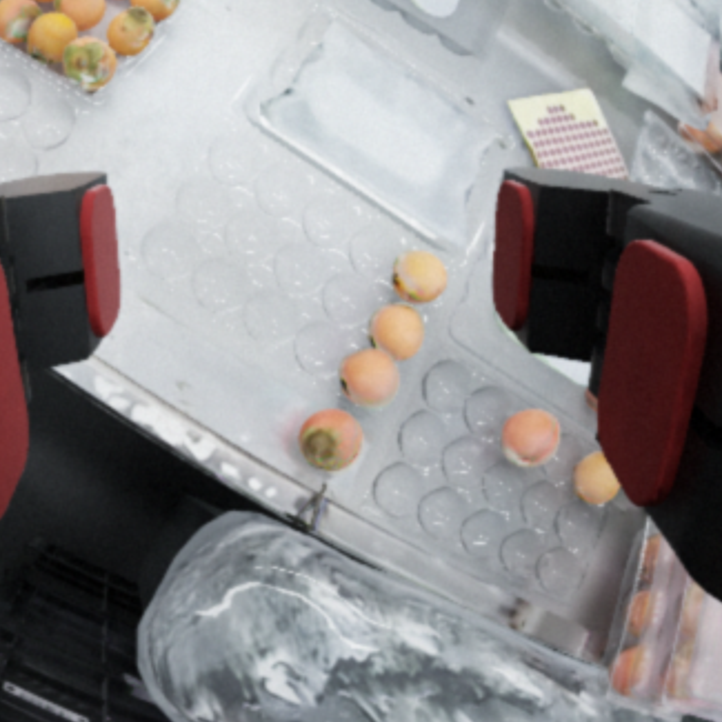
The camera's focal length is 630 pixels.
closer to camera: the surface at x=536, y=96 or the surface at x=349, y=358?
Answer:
surface at x=349, y=358
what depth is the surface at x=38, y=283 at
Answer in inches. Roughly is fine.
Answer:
5
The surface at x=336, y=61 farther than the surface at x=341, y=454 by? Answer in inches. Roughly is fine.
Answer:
3
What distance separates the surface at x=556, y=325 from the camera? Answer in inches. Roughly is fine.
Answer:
5
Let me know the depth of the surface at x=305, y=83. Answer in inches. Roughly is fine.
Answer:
20
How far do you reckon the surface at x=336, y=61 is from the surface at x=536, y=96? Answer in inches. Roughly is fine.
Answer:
9
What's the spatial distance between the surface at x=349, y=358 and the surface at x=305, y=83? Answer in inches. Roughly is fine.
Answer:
9
